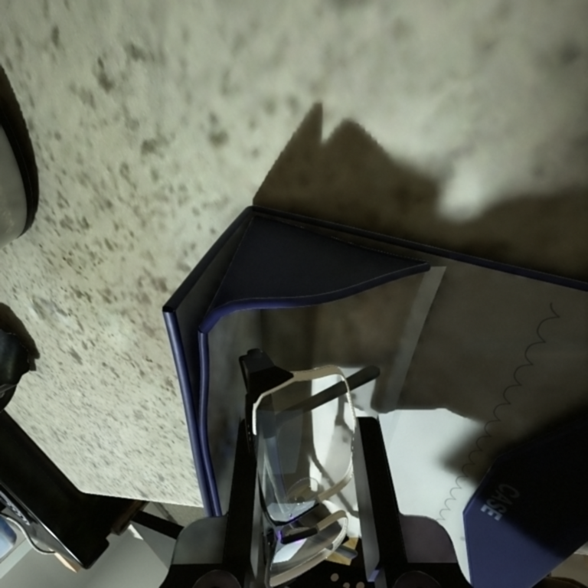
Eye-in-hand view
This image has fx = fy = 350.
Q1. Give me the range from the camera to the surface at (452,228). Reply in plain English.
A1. Relative to the camera, the surface at (452,228) sits at a depth of 3.5in.

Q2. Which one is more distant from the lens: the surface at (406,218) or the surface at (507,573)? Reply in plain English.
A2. In this photo, of the surface at (406,218) and the surface at (507,573), the more distant one is the surface at (507,573).

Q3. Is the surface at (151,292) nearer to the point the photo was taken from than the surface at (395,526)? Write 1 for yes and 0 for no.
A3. 0

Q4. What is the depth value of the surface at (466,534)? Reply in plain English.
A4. In camera coordinates, the surface at (466,534) has a depth of 5.4in.

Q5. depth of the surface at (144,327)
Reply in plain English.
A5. Relative to the camera, the surface at (144,327) sits at a depth of 7.4in.

